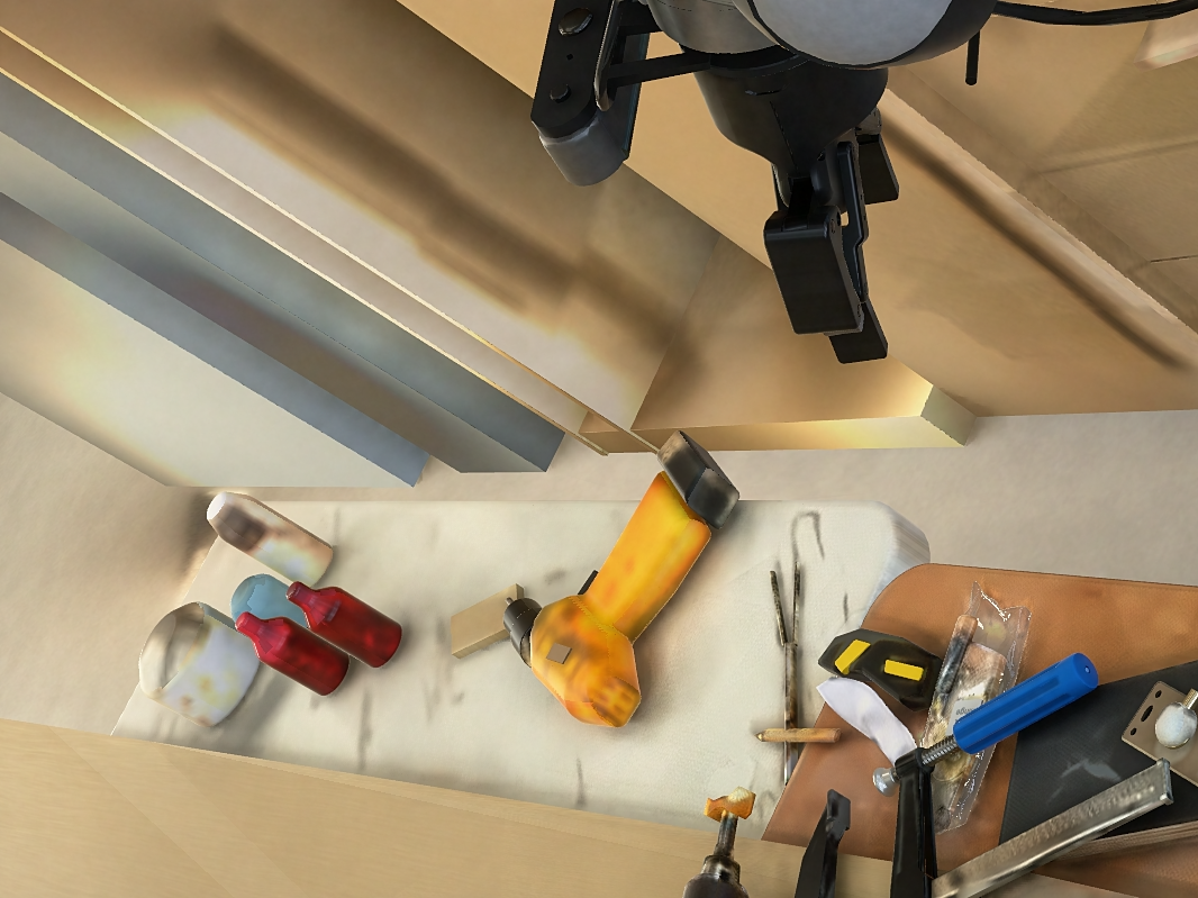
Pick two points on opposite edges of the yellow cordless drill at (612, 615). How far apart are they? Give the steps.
Physical size ≈ 21.6 cm
Endpoints: (543, 684), (738, 490)
Apparent size = √((738 − 543)² + (684 − 490)²) = 275 px
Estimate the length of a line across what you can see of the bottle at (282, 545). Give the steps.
Physical size ≈ 13.4 cm
Endpoints: (211, 502), (325, 571)
Apparent size = √((325 − 211)² + (571 − 502)²) = 133 px
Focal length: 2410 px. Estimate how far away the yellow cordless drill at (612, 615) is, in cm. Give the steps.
Distance = focal length × physical size / apparent size = 2410 × 21.6 / 275 = 189.3 cm
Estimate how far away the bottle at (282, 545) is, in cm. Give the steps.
Distance = focal length × physical size / apparent size = 2410 × 13.4 / 133 = 242.8 cm
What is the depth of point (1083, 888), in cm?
134.1
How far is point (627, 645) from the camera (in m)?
1.88
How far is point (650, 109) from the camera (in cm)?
269.2
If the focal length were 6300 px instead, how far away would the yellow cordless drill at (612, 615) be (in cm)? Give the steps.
Distance = focal length × physical size / apparent size = 6300 × 21.6 / 275 = 494.8 cm
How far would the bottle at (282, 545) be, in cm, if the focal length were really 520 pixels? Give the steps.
Distance = focal length × physical size / apparent size = 520 × 13.4 / 133 = 52.4 cm
